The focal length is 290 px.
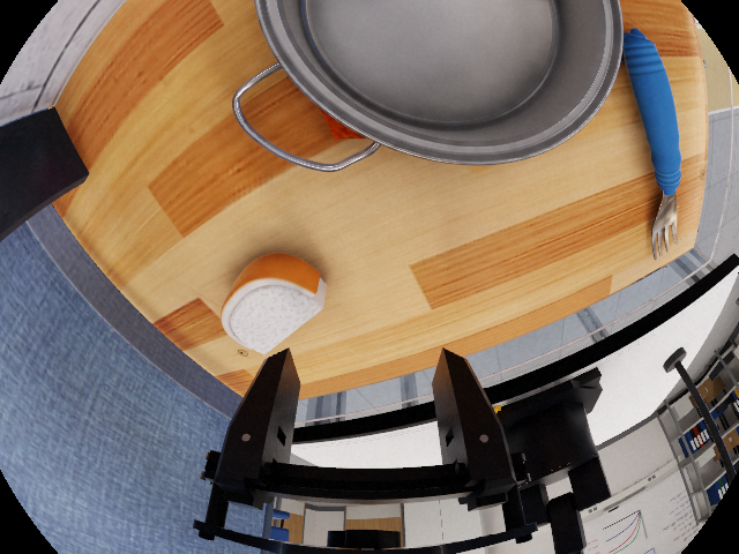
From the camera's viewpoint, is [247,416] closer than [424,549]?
No

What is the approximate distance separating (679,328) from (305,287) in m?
0.408

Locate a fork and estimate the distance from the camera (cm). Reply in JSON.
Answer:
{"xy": [664, 146], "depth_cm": 7.2}

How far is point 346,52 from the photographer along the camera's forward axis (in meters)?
0.073

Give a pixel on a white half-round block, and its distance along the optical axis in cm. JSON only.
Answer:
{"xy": [268, 316], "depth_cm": 12.7}

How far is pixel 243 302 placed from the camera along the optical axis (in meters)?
0.121

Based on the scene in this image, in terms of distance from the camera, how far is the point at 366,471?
0.071 metres

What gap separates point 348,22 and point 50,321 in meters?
0.209

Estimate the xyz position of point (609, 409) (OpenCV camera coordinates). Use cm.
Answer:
(36.7, 20.3, 29.8)

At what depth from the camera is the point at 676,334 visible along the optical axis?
0.200 metres

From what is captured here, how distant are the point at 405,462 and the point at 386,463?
0.027m

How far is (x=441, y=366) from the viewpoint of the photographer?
101mm

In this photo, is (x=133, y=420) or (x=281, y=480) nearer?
(x=281, y=480)

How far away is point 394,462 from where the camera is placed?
331 millimetres

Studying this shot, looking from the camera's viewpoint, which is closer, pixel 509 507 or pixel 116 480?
pixel 509 507

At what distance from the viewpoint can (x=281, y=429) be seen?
8.4 centimetres

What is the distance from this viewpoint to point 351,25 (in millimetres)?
67

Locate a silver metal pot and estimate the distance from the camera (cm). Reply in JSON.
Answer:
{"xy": [412, 61], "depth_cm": 7.5}

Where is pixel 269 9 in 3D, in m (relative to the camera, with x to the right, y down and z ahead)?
(-0.025, -0.067, 0.046)

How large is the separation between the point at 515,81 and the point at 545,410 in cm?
27.7
